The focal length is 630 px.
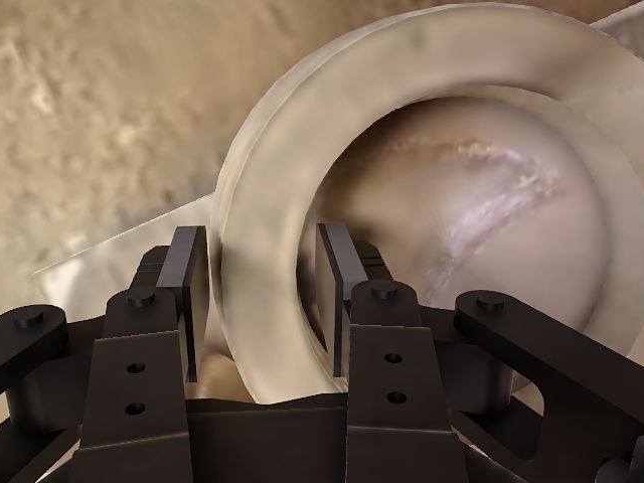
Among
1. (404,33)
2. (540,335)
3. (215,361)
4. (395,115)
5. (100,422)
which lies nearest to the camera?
(100,422)

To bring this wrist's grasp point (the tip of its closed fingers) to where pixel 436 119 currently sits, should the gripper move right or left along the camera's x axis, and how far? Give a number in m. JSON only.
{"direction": "right", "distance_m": 0.045}

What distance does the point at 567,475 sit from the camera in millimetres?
96

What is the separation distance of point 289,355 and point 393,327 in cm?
6.1

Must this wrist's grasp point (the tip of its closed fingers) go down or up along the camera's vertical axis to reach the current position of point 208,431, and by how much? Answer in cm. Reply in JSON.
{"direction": "down", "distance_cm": 1.7}

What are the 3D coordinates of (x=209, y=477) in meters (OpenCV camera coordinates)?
(-0.013, 0.028, 0.073)

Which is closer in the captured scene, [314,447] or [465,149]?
[314,447]

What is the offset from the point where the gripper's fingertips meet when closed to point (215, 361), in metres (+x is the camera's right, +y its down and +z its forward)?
(-0.031, 0.045, 0.117)

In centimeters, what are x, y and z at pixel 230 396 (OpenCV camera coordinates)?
(-3.4, 5.8, 23.2)

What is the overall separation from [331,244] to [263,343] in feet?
0.099

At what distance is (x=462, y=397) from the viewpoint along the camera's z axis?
114 mm

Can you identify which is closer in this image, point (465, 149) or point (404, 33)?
point (404, 33)

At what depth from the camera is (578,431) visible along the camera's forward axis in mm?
93

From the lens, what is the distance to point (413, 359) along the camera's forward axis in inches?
3.41

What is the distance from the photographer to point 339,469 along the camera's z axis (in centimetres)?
7.5

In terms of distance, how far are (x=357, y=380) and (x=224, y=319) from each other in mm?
72

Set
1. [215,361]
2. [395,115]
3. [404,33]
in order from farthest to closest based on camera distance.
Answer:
[215,361] → [395,115] → [404,33]

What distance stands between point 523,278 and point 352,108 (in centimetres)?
7.0

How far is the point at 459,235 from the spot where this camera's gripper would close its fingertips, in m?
0.055

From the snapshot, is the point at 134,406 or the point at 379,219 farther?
the point at 379,219

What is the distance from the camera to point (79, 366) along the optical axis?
0.346 feet

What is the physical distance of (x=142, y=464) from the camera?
0.207 feet

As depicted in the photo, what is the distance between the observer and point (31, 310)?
105 millimetres

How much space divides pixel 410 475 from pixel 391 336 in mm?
31

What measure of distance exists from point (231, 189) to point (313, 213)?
2.9 centimetres

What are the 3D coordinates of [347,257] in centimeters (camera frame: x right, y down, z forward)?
(0.5, 0.3, 13.4)

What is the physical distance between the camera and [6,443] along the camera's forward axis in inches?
4.14
